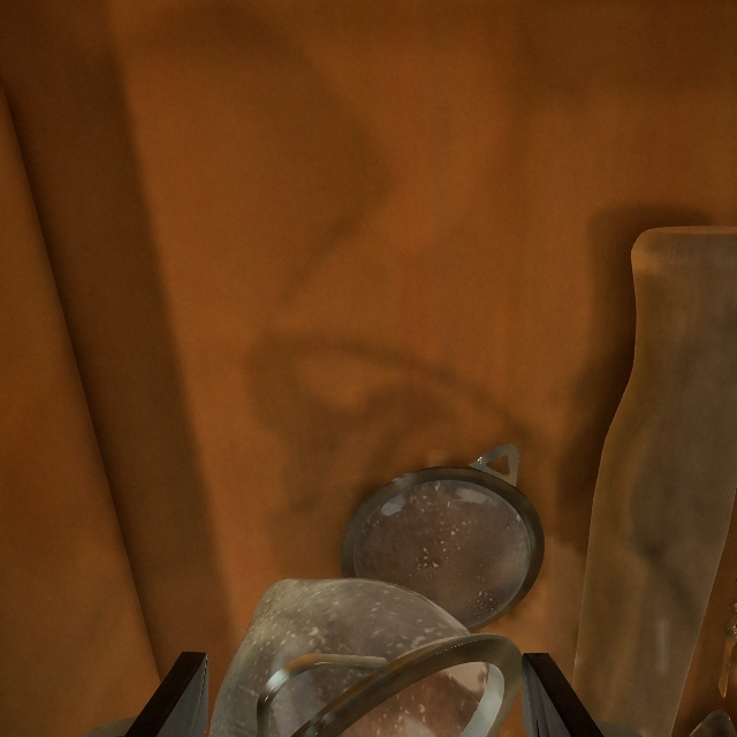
Q: I need to know: is pixel 144,141 nearer the camera than the metal strainer seen at 483,562 is?
1: Yes 2: No
A: 1: Yes
Q: How much is the distance from the metal strainer seen at 483,562 to pixel 545,632?
1: 0.04 metres 2: 0.08 metres 3: 0.06 metres 4: 0.03 metres
A: 3: 0.06 metres
Q: Depth estimate for pixel 488,479, please.
1: 0.05 metres 2: 0.19 metres 3: 0.10 metres
A: 2: 0.19 metres
Q: How much further from the lens than pixel 510,299 is pixel 549,597?
1: 0.01 metres 2: 0.02 metres 3: 0.04 metres
A: 3: 0.04 metres
Q: Estimate, in the real 3D scene, the distance from pixel 144,141 to pixel 562,298.
1: 0.14 metres 2: 0.21 metres
A: 1: 0.14 metres
Q: Estimate how far from the lens pixel 545,632 is.
1: 0.21 metres 2: 0.41 metres
A: 1: 0.21 metres
Q: How much further away from here is pixel 181,561 than pixel 562,298?
1: 0.05 metres 2: 0.03 metres
A: 2: 0.03 metres
